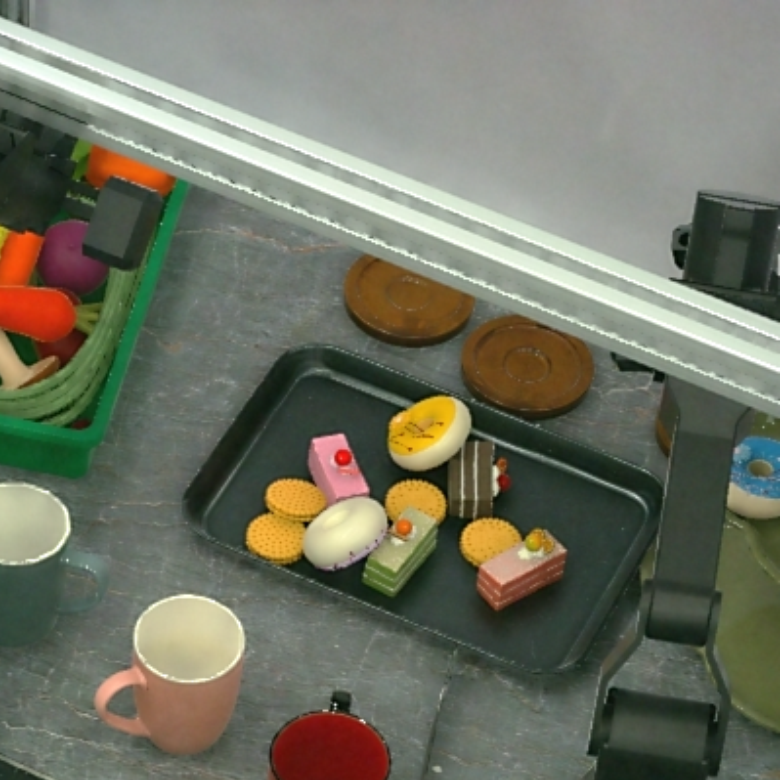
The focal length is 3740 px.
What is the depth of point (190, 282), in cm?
312.7
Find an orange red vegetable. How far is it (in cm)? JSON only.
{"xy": [28, 303], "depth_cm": 296.8}
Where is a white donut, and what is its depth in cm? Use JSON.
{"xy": [352, 540], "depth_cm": 287.6}
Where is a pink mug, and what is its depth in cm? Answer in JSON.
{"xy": [169, 665], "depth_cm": 281.0}
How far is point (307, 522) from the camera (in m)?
2.952
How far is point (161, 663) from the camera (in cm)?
280.5
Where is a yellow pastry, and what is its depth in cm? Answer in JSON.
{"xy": [419, 446], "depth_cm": 296.2}
